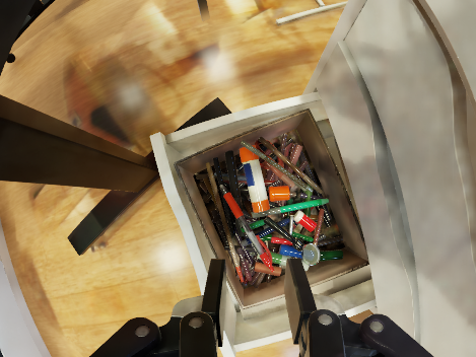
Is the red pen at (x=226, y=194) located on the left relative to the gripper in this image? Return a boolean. true
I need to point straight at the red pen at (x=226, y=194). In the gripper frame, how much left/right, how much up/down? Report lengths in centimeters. left by 3.0 centimetres, down by 4.3 centimetres
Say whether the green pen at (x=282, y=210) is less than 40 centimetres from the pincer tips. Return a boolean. true
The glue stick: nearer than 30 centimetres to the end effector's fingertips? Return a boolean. true
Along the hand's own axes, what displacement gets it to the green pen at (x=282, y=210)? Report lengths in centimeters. right by 5.0 centimetres, down by 6.8 centimetres, forward by 23.5 centimetres
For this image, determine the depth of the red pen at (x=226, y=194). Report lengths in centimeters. ~36.0 centimetres
